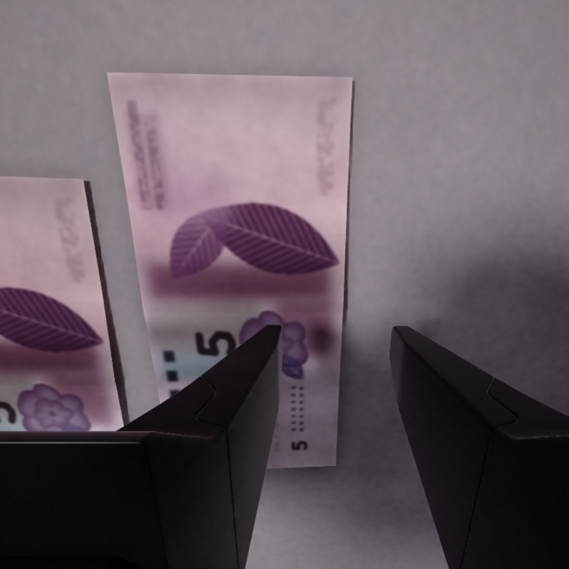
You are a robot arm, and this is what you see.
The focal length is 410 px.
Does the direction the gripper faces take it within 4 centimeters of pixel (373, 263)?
Yes.
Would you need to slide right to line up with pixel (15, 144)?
No.
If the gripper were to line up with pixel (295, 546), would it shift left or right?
Left, judging by the image.
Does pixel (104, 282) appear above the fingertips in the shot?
Yes.
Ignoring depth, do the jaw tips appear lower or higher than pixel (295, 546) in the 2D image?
The jaw tips are higher in the 2D image.
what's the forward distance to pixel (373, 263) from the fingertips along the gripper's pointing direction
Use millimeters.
26 millimeters ahead.
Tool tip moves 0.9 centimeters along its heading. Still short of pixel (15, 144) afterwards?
Yes.
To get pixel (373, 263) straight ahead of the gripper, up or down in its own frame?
The gripper should go up.
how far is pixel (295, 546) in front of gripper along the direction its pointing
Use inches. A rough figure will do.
Roughly 1 inch ahead of the tips.
